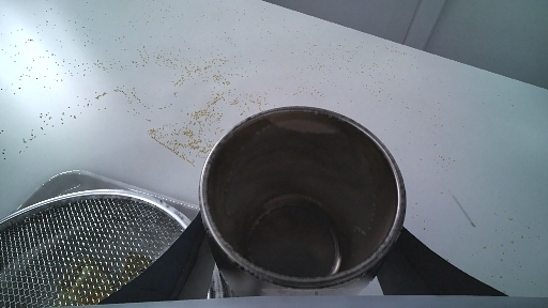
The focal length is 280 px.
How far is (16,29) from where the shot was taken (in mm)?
493

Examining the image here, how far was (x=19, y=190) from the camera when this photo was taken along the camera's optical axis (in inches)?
10.99

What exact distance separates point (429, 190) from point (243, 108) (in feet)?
0.764

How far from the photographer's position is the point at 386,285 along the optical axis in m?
0.119

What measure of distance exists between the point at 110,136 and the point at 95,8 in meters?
0.383

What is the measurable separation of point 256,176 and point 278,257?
1.77 inches

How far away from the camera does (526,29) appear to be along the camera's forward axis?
68.2cm

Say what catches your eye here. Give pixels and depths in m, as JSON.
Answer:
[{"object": "metal cup", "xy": [331, 212], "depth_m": 0.155}, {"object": "silver sieve", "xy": [11, 225], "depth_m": 0.203}]

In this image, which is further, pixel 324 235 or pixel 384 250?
pixel 324 235

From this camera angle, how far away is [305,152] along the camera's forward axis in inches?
5.19

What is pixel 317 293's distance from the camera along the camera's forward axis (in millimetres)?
75

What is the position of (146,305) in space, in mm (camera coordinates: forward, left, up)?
(20, 9, -11)

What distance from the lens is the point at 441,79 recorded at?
39.8 centimetres

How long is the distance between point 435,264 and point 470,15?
0.878m

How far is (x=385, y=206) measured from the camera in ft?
0.321

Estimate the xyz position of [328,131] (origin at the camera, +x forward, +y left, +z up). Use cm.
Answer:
(11.5, -2.2, 1.0)

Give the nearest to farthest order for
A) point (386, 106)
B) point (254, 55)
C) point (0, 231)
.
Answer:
point (0, 231)
point (386, 106)
point (254, 55)
